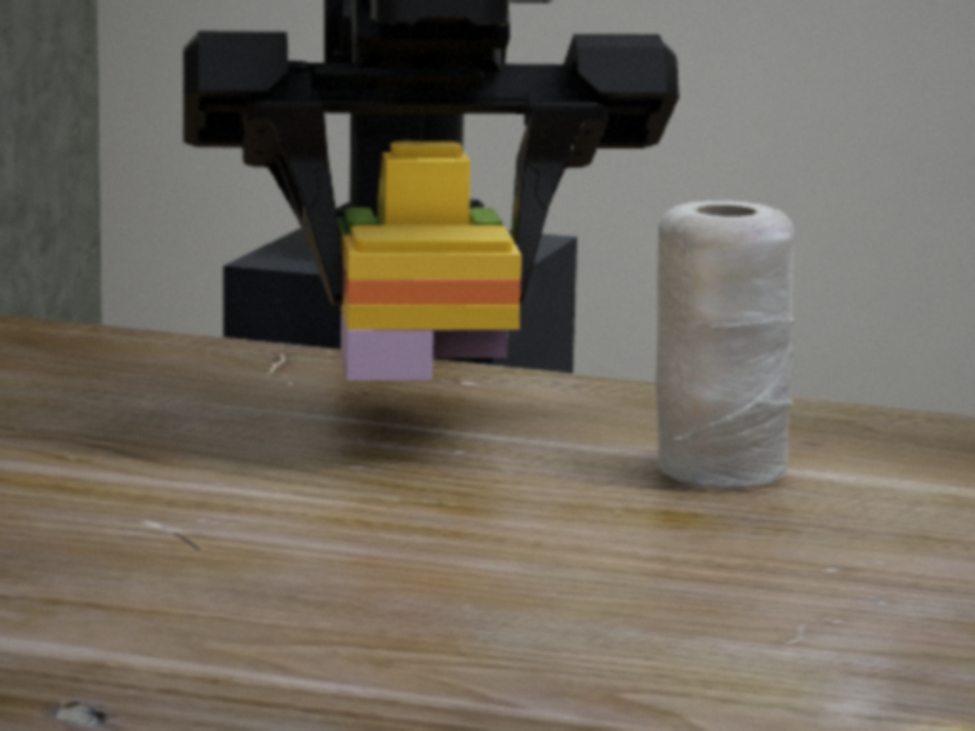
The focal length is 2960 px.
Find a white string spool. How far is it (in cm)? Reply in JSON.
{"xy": [711, 313], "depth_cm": 107.1}
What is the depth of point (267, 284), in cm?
144.7
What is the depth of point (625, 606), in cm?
95.3
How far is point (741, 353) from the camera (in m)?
1.074
